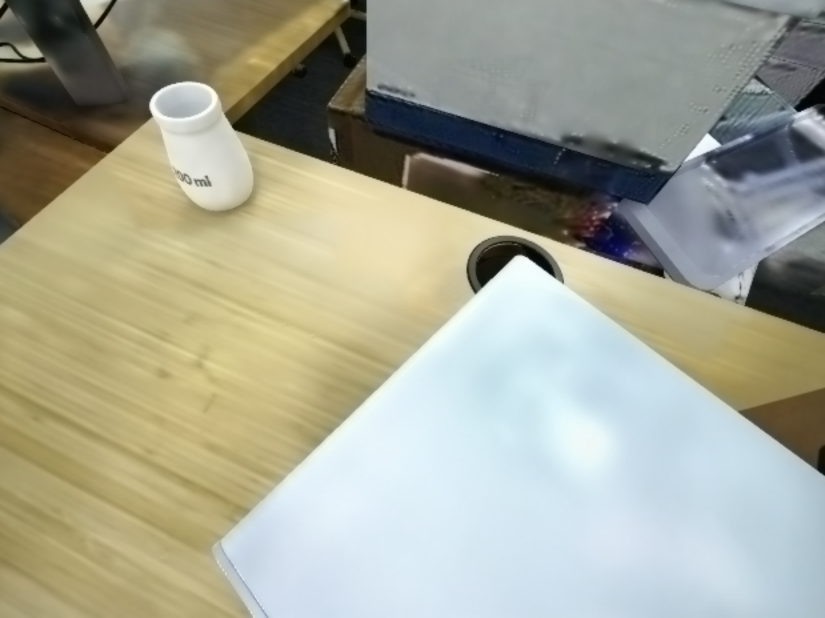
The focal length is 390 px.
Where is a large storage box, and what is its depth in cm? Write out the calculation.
Position in the image: (588, 100)
Endpoints: (366, 35), (724, 111)
Apparent span = √((724 - 366)² + (111 - 35)²) = 366 px
Actual span ≈ 47.5 cm
Depth = focal length · actual span / apparent span = 390 · 47.5 / 366 = 50.6 cm
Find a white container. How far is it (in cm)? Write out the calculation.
Position in the image: (196, 123)
Endpoints: (170, 161), (233, 130)
Apparent span = √((233 - 170)² + (161 - 130)²) = 70 px
Actual span ≈ 6.1 cm
Depth = focal length · actual span / apparent span = 390 · 6.1 / 70 = 34.0 cm
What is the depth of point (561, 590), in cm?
11.6
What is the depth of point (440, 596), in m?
0.11
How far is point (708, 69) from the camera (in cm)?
44.6
